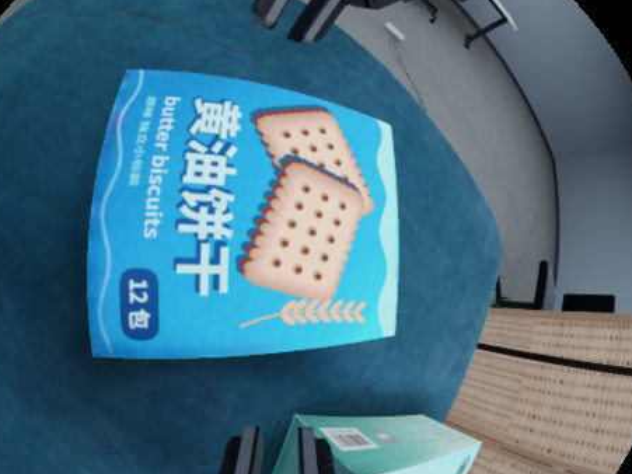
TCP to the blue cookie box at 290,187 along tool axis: 6 centimetres.
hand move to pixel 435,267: Right by 15 centimetres, up by 3 centimetres, forward by 16 centimetres.
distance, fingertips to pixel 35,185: 21 centimetres.
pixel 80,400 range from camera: 12 centimetres.
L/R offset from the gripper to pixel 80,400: Left by 13 centimetres.
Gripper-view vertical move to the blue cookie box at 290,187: Up.
